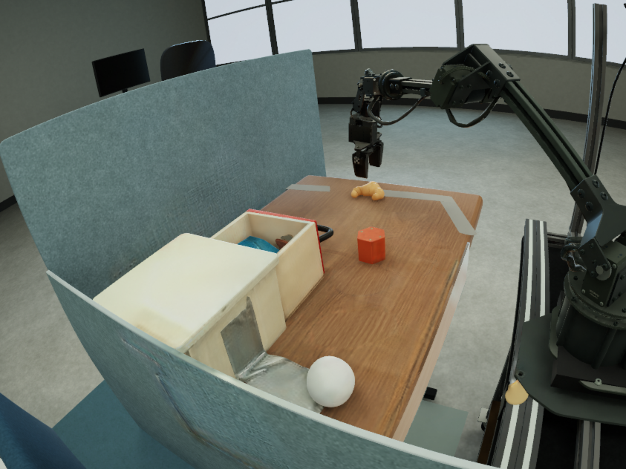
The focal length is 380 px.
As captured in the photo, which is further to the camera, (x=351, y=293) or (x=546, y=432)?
(x=351, y=293)

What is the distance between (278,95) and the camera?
74.2 cm

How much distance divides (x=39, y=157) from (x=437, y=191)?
2.241ft

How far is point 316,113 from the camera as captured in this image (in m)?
0.88

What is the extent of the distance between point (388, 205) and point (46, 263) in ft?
1.88

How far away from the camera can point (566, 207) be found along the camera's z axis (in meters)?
1.91

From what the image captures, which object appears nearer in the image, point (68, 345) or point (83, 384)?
point (83, 384)

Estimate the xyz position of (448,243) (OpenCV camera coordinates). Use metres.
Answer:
(0.211, 0.014, 0.561)

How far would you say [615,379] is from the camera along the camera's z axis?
10.10 inches

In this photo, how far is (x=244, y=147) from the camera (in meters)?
0.68

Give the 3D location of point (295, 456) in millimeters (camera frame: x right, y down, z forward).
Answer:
(-13, 160, 238)

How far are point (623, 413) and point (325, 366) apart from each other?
1.014 ft

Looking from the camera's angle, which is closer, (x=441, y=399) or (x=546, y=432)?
(x=546, y=432)

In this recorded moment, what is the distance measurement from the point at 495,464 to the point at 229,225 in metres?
0.43

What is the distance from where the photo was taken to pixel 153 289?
367 mm

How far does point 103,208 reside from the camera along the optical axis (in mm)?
452

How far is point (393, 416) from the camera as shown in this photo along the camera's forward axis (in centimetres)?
32.1
